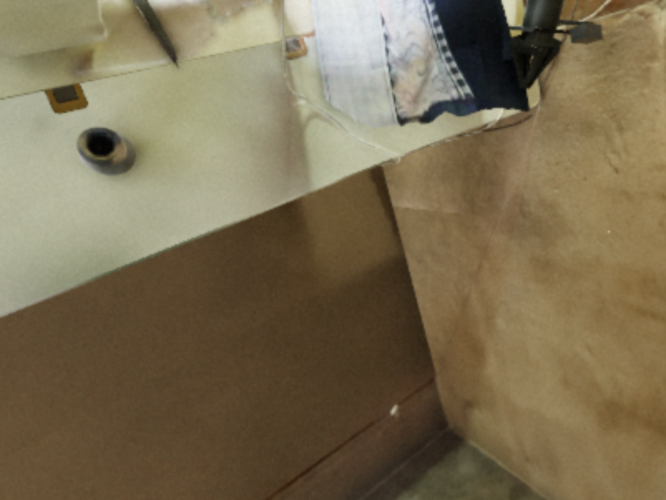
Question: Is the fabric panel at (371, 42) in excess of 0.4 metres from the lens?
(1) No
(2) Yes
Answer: (2) Yes

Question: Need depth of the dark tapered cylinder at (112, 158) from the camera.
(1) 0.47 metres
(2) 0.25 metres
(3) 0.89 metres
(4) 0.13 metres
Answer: (1) 0.47 metres

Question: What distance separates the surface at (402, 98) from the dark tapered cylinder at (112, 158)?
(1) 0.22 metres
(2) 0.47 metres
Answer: (2) 0.47 metres

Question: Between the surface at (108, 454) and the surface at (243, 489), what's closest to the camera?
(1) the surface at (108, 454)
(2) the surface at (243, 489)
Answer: (1) the surface at (108, 454)

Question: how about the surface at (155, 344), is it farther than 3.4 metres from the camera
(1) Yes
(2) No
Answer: (2) No

